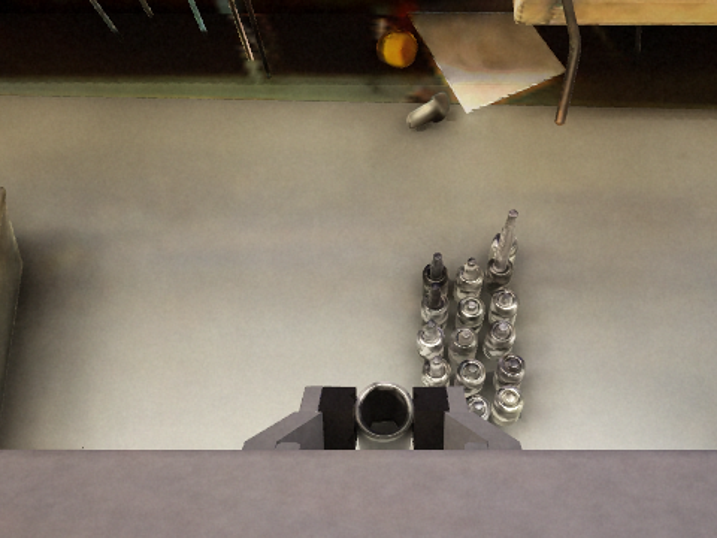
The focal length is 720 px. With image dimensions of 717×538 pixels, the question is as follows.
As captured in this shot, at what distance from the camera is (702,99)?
439mm

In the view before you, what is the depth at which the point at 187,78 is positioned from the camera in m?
0.471

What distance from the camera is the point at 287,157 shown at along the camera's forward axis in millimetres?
437

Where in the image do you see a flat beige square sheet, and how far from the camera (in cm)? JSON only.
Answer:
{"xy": [484, 44], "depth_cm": 46.8}

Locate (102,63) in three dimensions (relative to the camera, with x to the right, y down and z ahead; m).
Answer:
(-0.166, -0.134, 0.482)

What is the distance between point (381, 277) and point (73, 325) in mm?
166

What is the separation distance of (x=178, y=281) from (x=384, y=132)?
0.151 metres

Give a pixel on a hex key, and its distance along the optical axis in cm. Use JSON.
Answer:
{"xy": [565, 100], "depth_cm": 32.3}

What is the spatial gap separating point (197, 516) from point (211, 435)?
0.228m

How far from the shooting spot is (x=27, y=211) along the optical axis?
0.431 metres

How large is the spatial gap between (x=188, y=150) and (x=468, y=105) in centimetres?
17.3

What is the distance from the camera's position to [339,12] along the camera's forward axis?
0.490 metres

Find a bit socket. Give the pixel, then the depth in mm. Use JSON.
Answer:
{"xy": [493, 278], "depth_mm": 369}

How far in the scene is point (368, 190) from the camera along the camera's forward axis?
423 mm

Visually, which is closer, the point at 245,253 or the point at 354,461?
the point at 354,461

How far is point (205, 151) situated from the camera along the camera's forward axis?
0.443 metres

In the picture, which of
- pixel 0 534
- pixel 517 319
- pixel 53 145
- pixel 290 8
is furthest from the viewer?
pixel 290 8

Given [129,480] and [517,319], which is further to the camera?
[517,319]

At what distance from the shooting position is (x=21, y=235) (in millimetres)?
423

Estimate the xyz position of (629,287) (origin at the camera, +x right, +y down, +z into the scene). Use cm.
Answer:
(14.6, 1.0, 38.3)
